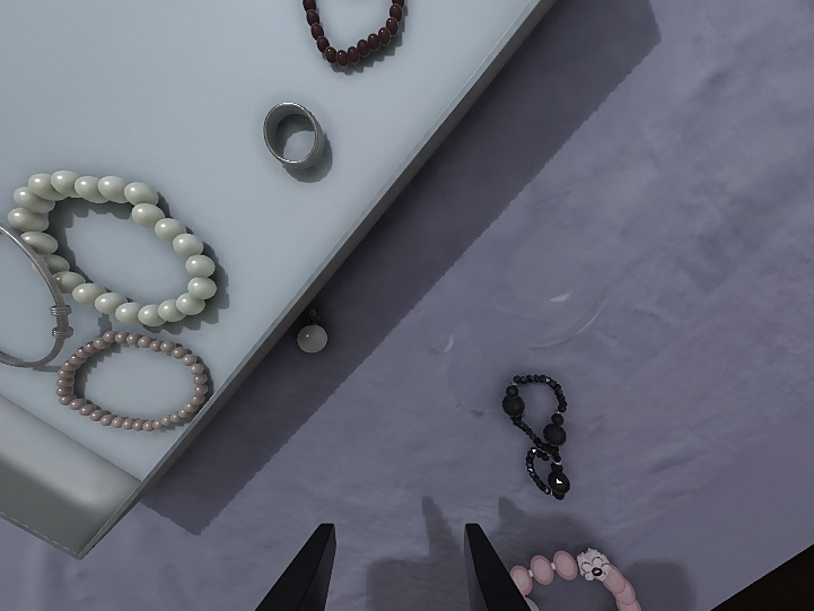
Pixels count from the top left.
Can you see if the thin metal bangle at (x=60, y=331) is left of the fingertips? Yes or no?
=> Yes.
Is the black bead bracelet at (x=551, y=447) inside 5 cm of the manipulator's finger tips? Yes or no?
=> No.
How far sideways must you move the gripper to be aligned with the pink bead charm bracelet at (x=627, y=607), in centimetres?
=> Right by 13.0 cm.
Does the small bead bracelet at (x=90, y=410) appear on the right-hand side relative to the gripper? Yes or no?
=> No.
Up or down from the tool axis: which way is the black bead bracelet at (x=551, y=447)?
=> Down.
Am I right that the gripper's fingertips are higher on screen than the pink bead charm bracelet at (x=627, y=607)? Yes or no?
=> Yes.
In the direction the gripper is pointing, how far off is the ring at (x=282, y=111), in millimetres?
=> Around 57 mm.
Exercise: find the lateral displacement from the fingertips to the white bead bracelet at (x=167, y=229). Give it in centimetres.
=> Left by 9.8 cm.
